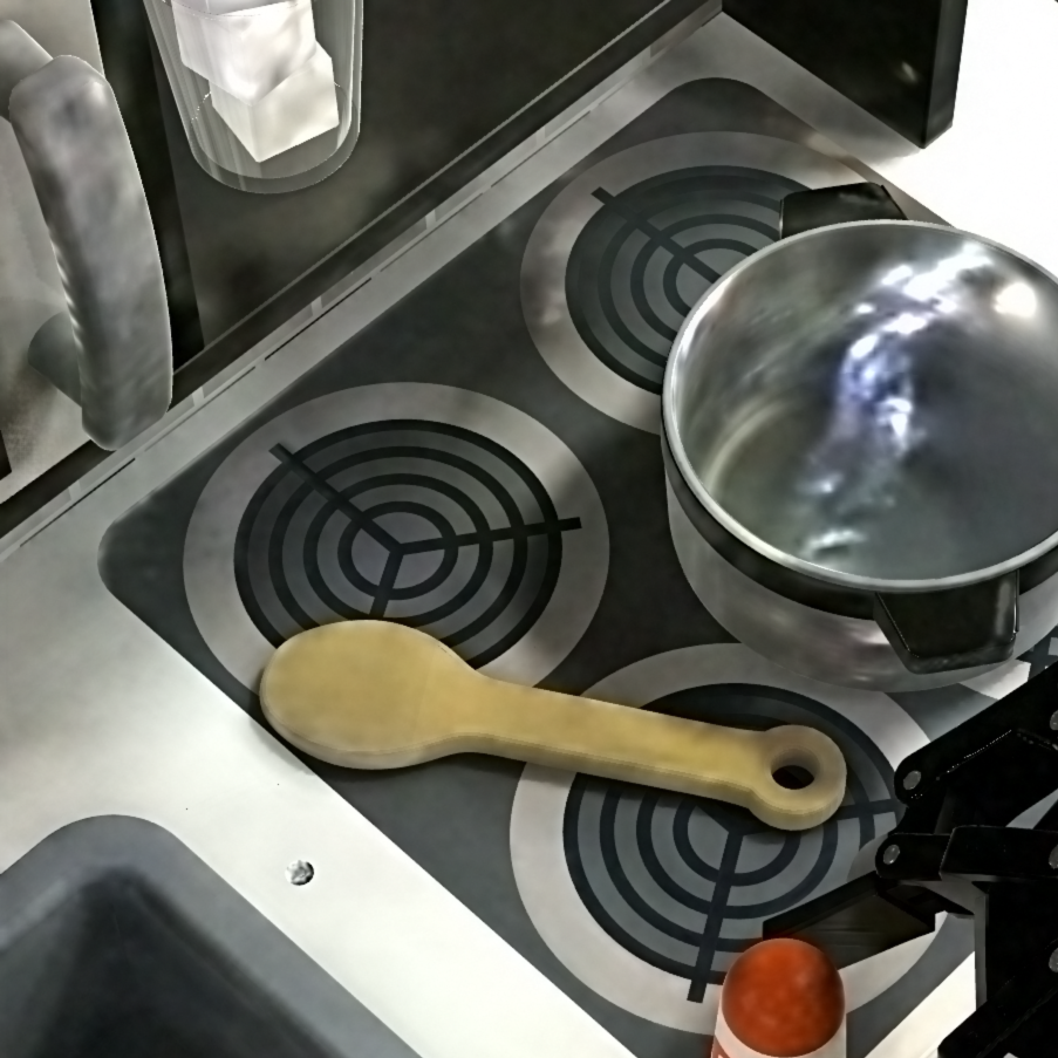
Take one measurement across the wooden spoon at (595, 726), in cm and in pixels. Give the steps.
Physical size ≈ 15.6 cm
Edges: (261, 679), (844, 762)
Size in pixels = √((844 − 261)² + (762 − 679)²) = 589 px
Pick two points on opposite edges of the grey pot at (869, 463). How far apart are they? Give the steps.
Physical size ≈ 13.1 cm
Edges: (779, 666), (987, 238)
Size in pixels = √((987 − 779)² + (666 − 238)²) = 476 px
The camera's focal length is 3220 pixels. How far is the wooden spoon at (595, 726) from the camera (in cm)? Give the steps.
Distance from the camera = focal length × physical size ÷ size in pixels = 3220 × 15.6 ÷ 589 = 85.3 cm
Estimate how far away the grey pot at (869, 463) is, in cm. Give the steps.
Distance from the camera = focal length × physical size ÷ size in pixels = 3220 × 13.1 ÷ 476 = 88.6 cm
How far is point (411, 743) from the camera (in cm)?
84.2
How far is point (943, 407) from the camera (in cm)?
91.1
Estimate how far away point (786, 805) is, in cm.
83.0
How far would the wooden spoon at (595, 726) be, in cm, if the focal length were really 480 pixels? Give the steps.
Distance from the camera = focal length × physical size ÷ size in pixels = 480 × 15.6 ÷ 589 = 12.7 cm
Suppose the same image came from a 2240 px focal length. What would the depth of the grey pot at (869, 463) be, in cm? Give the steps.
Distance from the camera = focal length × physical size ÷ size in pixels = 2240 × 13.1 ÷ 476 = 61.6 cm
